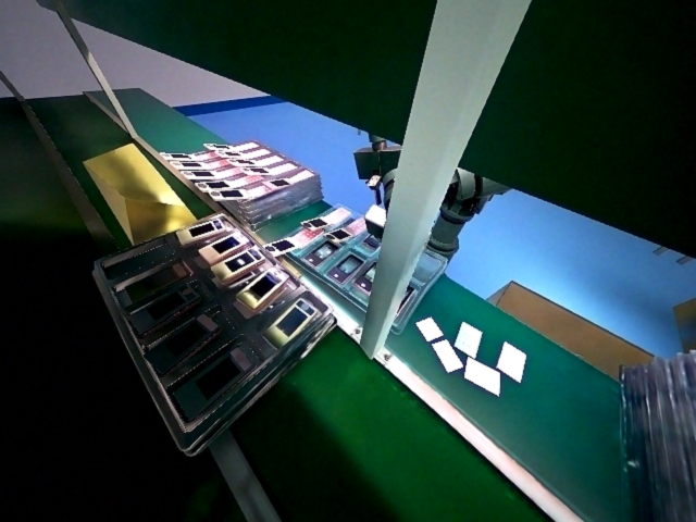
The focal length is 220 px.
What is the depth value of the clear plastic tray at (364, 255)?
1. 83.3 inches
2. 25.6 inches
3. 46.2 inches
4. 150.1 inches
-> 2
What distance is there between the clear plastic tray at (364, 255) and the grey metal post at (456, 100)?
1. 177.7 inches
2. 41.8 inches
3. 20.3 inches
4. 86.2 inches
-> 3
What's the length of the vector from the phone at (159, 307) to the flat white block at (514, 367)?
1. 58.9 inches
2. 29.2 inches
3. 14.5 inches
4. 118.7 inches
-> 2
